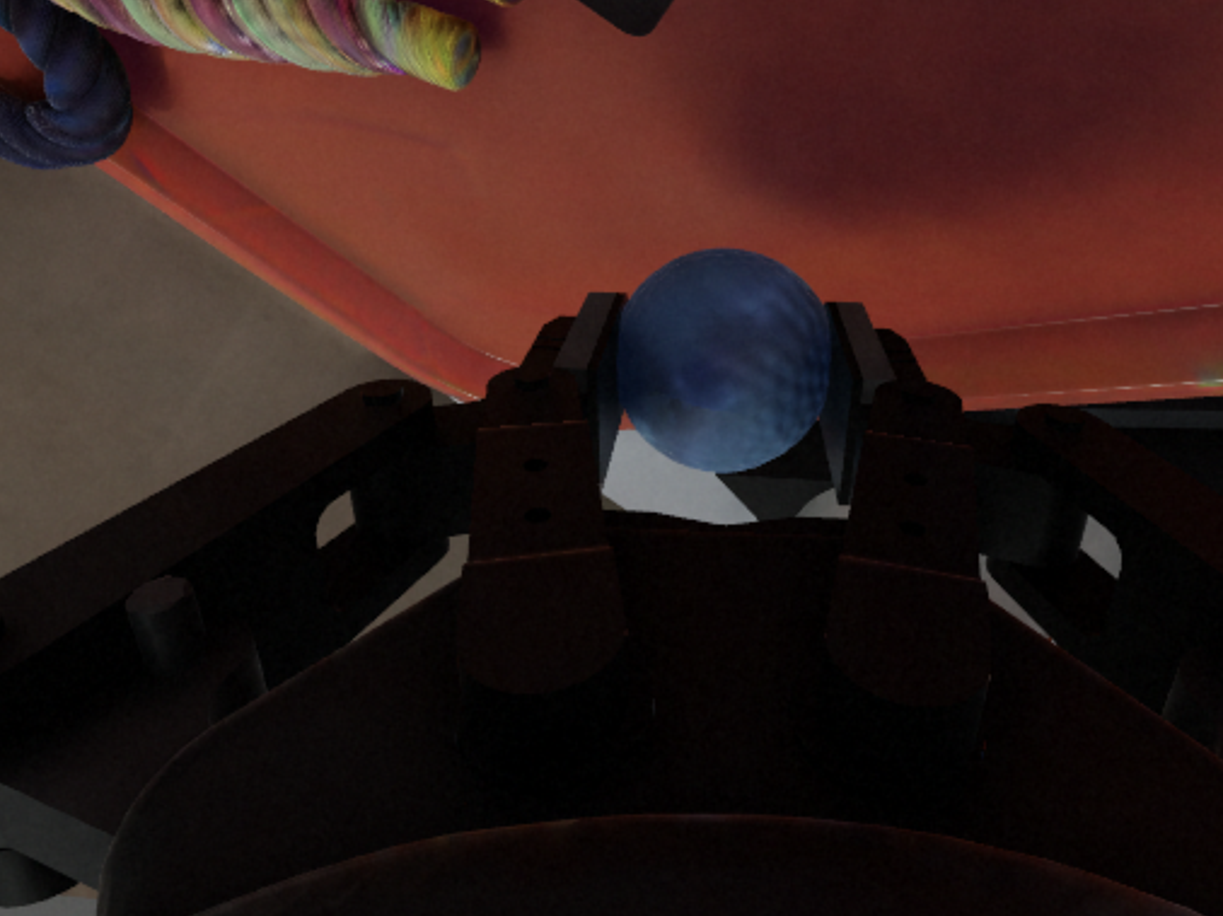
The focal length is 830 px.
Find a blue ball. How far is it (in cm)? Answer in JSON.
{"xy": [738, 363], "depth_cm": 13.2}
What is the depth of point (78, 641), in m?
0.069
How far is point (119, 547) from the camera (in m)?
0.078
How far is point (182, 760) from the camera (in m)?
0.059
